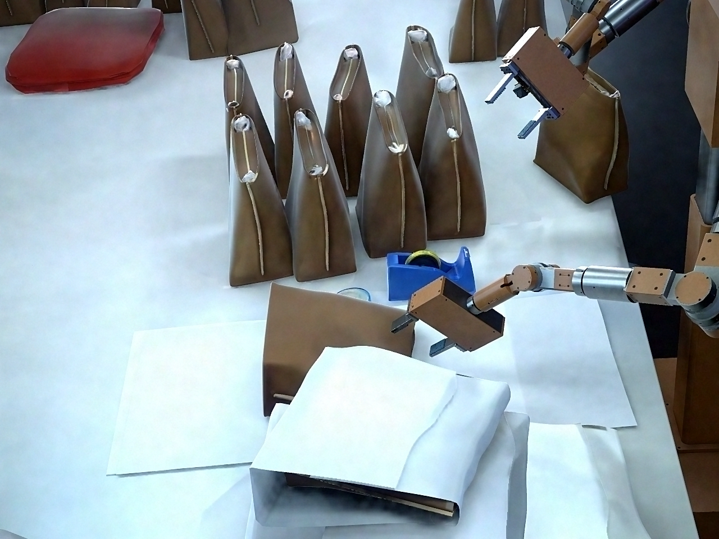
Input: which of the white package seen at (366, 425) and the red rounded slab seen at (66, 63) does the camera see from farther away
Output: the red rounded slab
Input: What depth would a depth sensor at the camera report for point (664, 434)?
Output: approx. 2.05 m
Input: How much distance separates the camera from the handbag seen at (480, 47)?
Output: approx. 3.44 m
